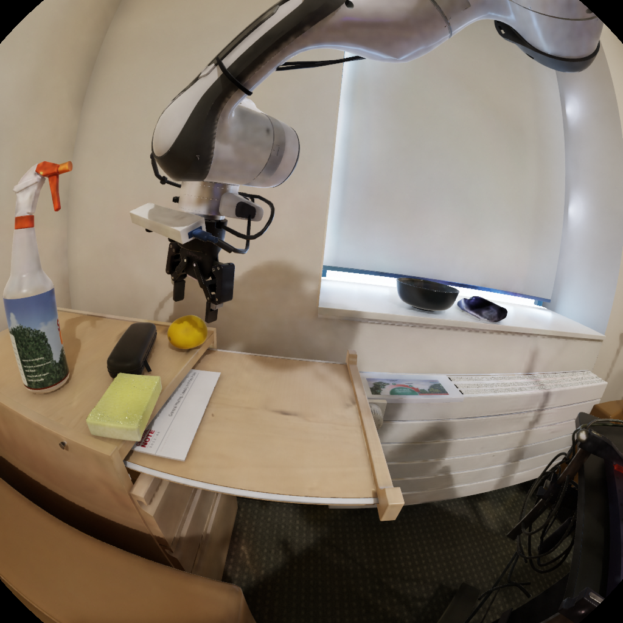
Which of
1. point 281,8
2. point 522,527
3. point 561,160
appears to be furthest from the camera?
point 561,160

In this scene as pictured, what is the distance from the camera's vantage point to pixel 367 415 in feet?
1.33

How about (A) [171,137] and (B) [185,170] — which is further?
(B) [185,170]

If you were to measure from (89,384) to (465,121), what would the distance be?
140.8 cm

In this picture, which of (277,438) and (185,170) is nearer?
(185,170)

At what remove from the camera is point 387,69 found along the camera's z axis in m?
0.80

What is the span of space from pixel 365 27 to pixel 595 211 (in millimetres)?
1375

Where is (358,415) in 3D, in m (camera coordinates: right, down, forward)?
(0.073, 0.161, 0.416)

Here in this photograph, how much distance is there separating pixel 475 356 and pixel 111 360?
34.11 inches

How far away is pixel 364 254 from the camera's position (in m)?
1.01

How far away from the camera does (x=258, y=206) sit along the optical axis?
38.7 cm

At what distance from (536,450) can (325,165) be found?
1.14 m

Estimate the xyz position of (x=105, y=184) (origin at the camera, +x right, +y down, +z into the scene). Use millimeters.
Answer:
(-571, -353, 583)

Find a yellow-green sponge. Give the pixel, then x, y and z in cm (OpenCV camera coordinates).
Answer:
(114, 407), at (-23.1, 11.3, 26.2)

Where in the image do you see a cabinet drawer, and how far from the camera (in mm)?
(180, 561), 297 mm

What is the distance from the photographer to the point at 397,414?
24.67 inches

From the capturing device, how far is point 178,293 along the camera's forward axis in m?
0.47

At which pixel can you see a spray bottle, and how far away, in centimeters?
[51,362], 27.2 centimeters

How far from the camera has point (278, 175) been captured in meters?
0.31

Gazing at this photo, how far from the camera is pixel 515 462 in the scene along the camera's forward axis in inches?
28.05
